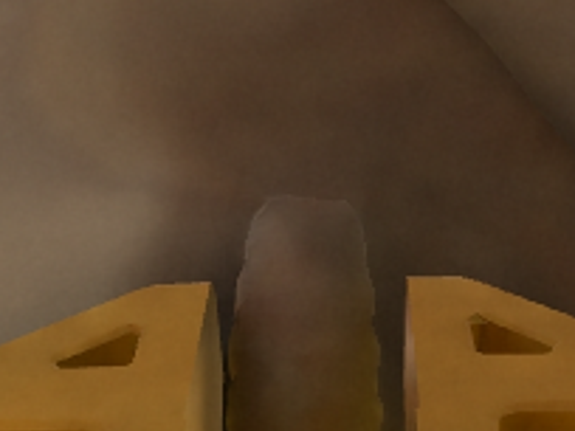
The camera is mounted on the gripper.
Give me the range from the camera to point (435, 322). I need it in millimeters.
85 mm
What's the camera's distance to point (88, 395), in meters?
0.077 m
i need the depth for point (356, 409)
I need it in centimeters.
8.7 cm
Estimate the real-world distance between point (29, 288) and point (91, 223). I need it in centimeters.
0.7 cm
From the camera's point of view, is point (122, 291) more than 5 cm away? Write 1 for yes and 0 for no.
1
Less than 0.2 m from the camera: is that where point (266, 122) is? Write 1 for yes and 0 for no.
1
